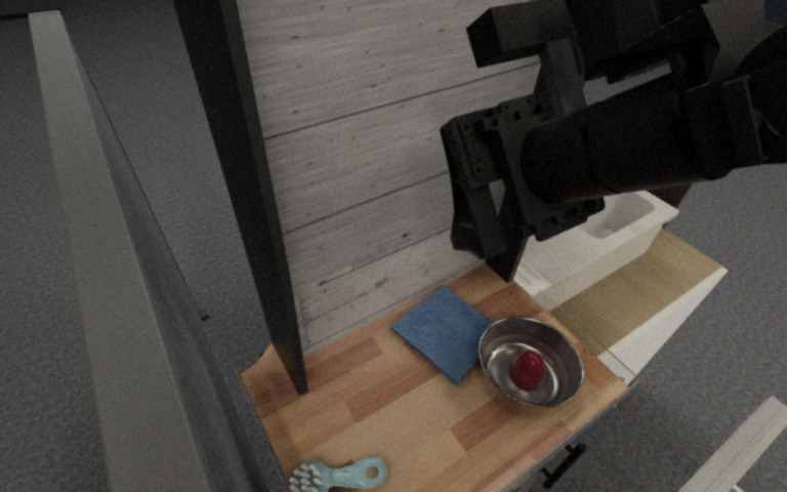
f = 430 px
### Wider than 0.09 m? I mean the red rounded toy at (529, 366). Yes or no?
no

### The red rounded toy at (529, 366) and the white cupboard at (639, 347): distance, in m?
That's roughly 0.450 m.

